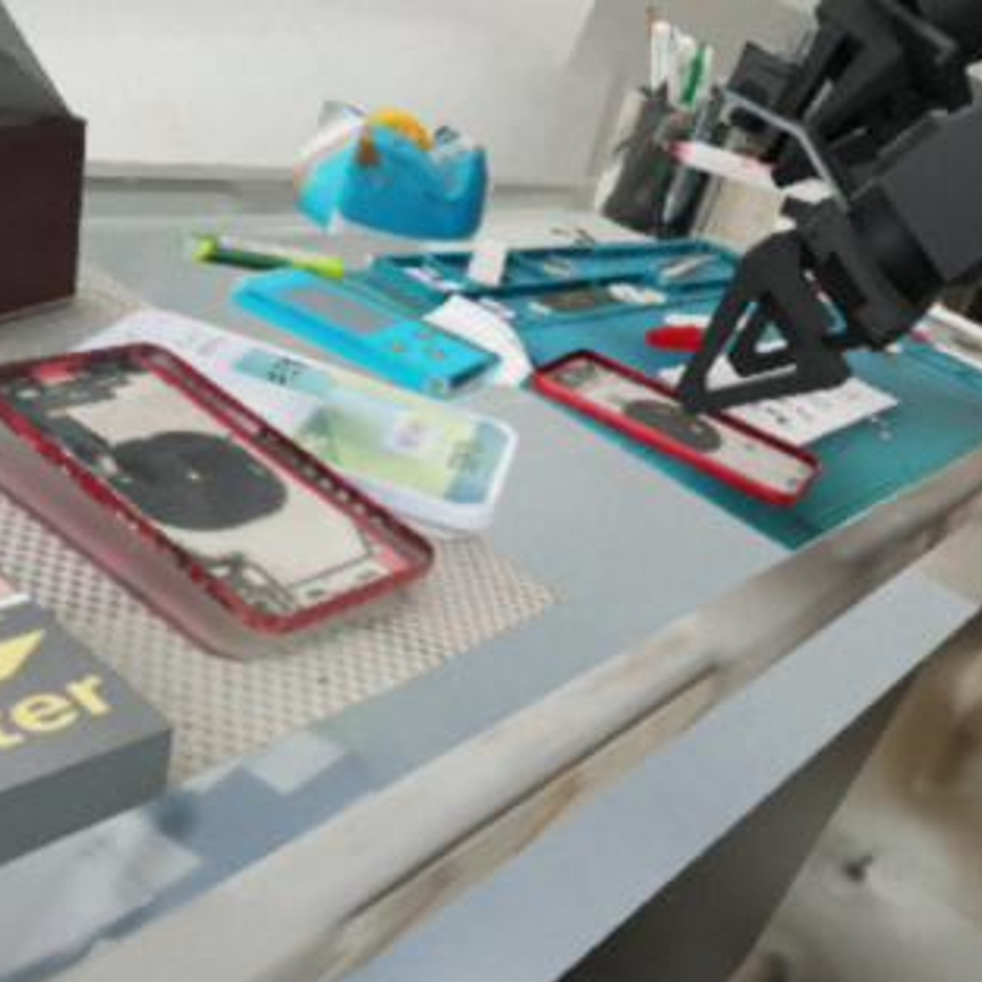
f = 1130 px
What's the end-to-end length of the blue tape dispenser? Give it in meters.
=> 0.120m
